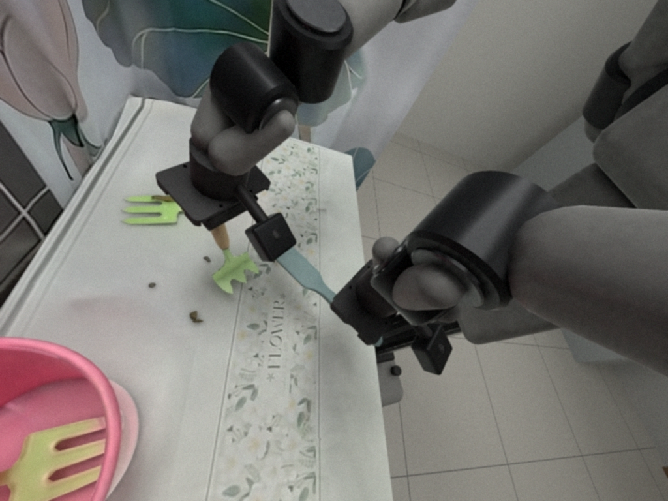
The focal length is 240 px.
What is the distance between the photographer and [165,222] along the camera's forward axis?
0.456m

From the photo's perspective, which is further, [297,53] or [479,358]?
[479,358]

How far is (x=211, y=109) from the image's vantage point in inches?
8.19

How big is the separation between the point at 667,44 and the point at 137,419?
0.709 meters

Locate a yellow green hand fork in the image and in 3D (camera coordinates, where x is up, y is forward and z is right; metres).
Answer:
(30, 477), at (-0.227, 0.244, -0.302)

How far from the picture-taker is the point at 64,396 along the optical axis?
12.15 inches

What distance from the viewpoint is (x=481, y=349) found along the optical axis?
1524mm

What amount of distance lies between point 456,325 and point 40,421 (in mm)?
702

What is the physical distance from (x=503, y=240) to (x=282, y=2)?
22.0 cm

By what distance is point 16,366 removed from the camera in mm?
243

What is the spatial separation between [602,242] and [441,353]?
0.729 feet

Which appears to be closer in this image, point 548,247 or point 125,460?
point 548,247

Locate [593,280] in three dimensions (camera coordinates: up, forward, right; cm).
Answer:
(-1.0, 8.5, 9.0)

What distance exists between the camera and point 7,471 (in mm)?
235

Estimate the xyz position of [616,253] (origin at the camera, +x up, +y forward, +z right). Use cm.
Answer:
(-0.1, 8.2, 9.5)

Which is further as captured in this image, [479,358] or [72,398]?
[479,358]

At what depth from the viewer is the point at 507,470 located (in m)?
1.213

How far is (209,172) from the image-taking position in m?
0.226

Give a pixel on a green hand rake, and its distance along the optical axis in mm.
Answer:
(222, 240), 363 mm
